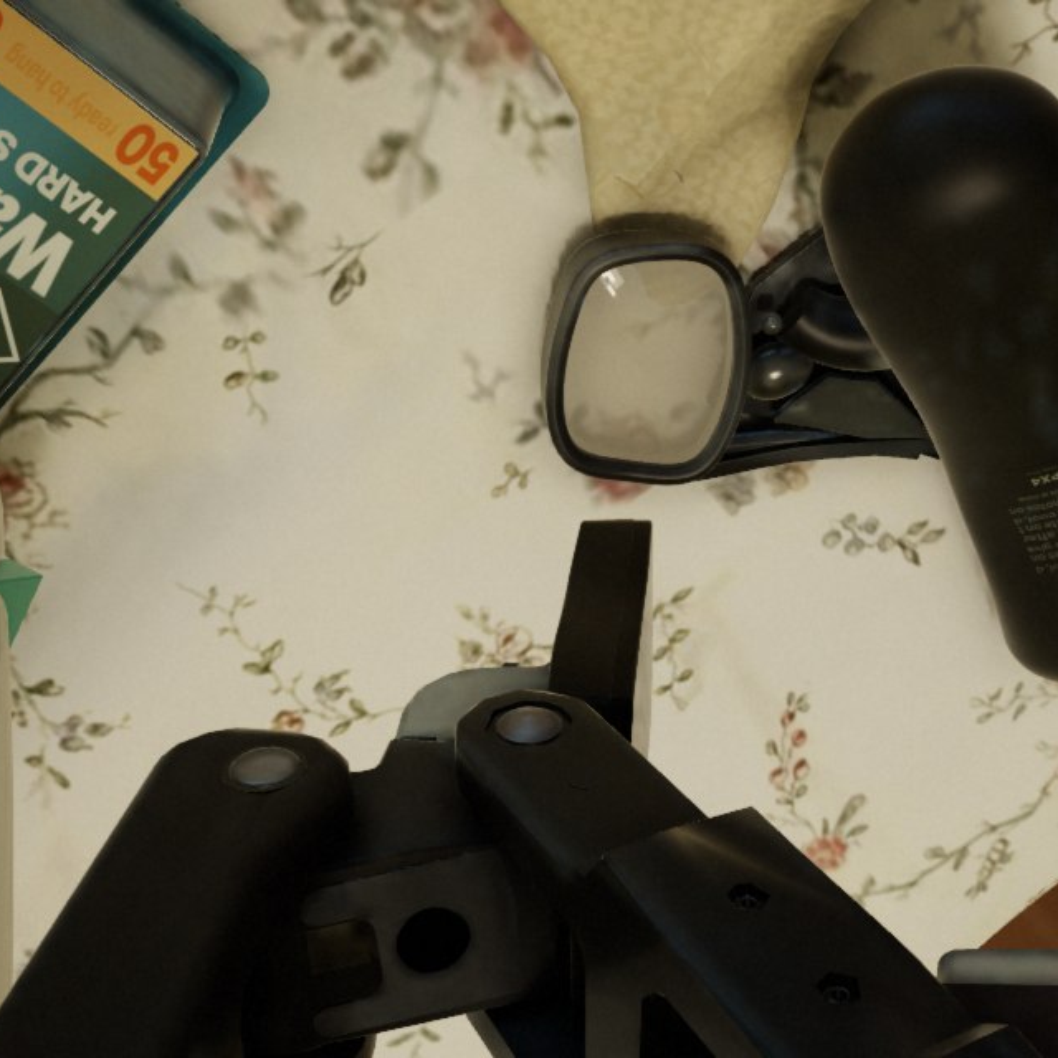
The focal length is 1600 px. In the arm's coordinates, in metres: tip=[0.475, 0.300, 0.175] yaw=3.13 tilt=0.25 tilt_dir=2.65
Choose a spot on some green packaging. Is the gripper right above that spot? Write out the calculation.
Green packaging: pixel (15, 594)
Spot straight below the gripper: (661, 93)
Offset right in the image ≈ -0.137 m
Offset up in the image ≈ -0.086 m
Image right, in the arm's axes = (cos(yaw), sin(yaw)) = (cos(3.13), sin(3.13)) = (-1.000, 0.012)
Image up, in the arm's axes = (-sin(yaw), cos(yaw)) = (-0.012, -1.000)
Move = offset right · image right + offset up · image up = -0.137 · (-1.000, 0.012) + (-0.086) · (-0.012, -1.000) = (0.138, 0.084) m
Target = tip + move = (0.475, 0.300) + (0.138, 0.084) = (0.613, 0.384) m
Distance to move = √(0.138² + 0.084²) = 0.162 m
Lined up (within 0.02 m)? 0.162 ≥ 0.02, so no
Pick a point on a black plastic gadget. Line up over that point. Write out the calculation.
Black plastic gadget: pixel (643, 305)
Spot straight below the gripper: (661, 93)
Offset right in the image ≈ -0.005 m
Offset up in the image ≈ -0.043 m
Image right, in the arm's axes = (cos(yaw), sin(yaw)) = (cos(3.13), sin(3.13)) = (-1.000, 0.012)
Image up, in the arm's axes = (-sin(yaw), cos(yaw)) = (-0.012, -1.000)
Move = offset right · image right + offset up · image up = -0.005 · (-1.000, 0.012) + (-0.043) · (-0.012, -1.000) = (0.006, 0.043) m
Target = tip + move = (0.475, 0.300) + (0.006, 0.043) = (0.481, 0.343) m
Distance to move = √(0.006² + 0.043²) = 0.043 m
Lined up to begin with (within 0.02 m)? 0.043 ≥ 0.02, so no
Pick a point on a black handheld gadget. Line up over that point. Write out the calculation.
Black handheld gadget: pixel (949, 293)
Spot straight below the gripper: (661, 93)
Offset right in the image ≈ 0.043 m
Offset up in the image ≈ -0.022 m
Image right, in the arm's axes = (cos(yaw), sin(yaw)) = (cos(3.13), sin(3.13)) = (-1.000, 0.012)
Image up, in the arm's axes = (-sin(yaw), cos(yaw)) = (-0.012, -1.000)
Move = offset right · image right + offset up · image up = 0.043 · (-1.000, 0.012) + (-0.022) · (-0.012, -1.000) = (-0.043, 0.023) m
Target = tip + move = (0.475, 0.300) + (-0.043, 0.023) = (0.432, 0.323) m
Distance to move = √((-0.043)² + 0.023²) = 0.049 m
Lined up to begin with (within 0.02 m)? 0.049 ≥ 0.02, so no
